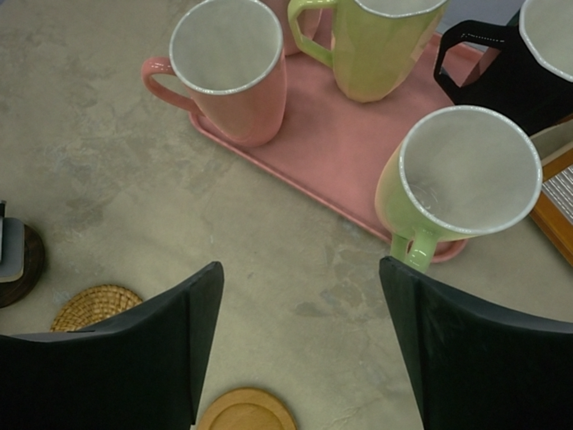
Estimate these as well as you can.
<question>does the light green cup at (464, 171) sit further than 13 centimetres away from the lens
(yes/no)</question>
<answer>Yes</answer>
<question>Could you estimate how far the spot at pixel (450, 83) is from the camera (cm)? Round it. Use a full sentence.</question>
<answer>From the viewpoint of this photo, the spot at pixel (450, 83) is 23 centimetres away.</answer>
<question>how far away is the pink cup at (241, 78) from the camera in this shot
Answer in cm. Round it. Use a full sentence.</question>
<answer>Along the camera's viewing axis, the pink cup at (241, 78) is 27 centimetres out.</answer>
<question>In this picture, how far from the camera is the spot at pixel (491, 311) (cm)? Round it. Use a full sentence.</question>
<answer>The spot at pixel (491, 311) is at a depth of 8 centimetres.</answer>
